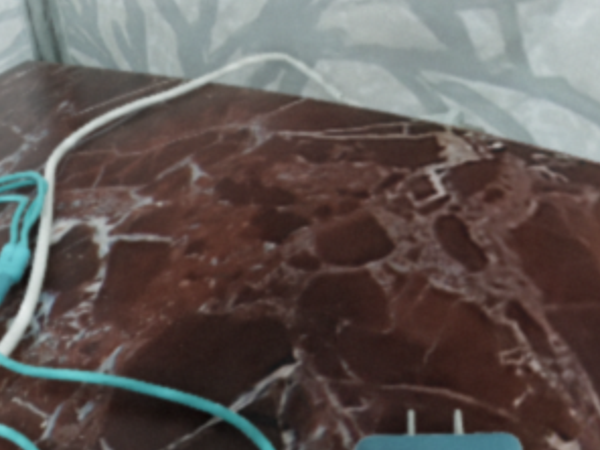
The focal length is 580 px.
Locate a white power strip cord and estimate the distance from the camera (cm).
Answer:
(9, 339), 20.2 cm

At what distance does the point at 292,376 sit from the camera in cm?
18.2

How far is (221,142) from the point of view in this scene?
1.063ft

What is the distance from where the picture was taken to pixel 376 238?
237 mm

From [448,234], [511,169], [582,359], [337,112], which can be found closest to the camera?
[582,359]

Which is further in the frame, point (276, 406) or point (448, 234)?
point (448, 234)

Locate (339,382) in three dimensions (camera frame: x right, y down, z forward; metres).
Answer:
(0.012, 0.050, 0.177)

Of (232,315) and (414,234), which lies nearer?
(232,315)

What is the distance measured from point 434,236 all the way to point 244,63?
241mm

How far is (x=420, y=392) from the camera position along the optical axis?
6.69 inches

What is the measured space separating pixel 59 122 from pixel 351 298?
28.1cm

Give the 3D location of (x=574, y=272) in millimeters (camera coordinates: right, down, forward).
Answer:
(106, 18, 206)

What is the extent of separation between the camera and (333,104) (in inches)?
13.84

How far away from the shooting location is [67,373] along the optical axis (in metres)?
0.18

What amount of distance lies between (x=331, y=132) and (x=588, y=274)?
0.17 metres

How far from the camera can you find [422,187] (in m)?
0.27

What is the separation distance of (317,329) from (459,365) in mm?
51

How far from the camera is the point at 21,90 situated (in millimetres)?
468
